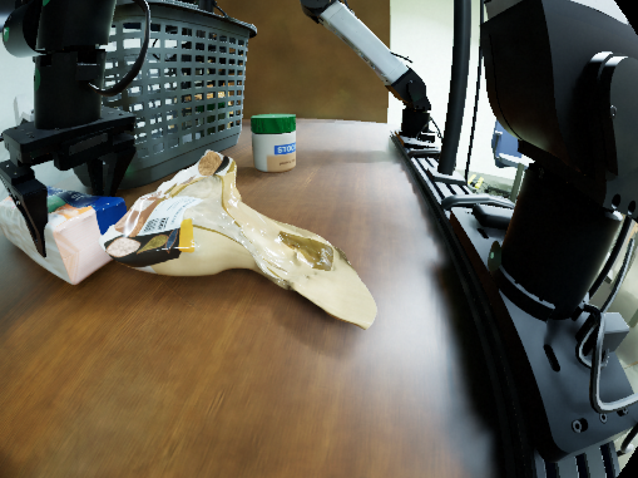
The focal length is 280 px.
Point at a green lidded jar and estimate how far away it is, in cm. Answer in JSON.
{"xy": [280, 157], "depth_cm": 38.8}
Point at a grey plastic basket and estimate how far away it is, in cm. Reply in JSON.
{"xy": [172, 156], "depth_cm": 40.0}
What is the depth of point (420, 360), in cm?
12.9
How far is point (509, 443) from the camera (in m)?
0.072
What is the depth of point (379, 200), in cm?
31.5
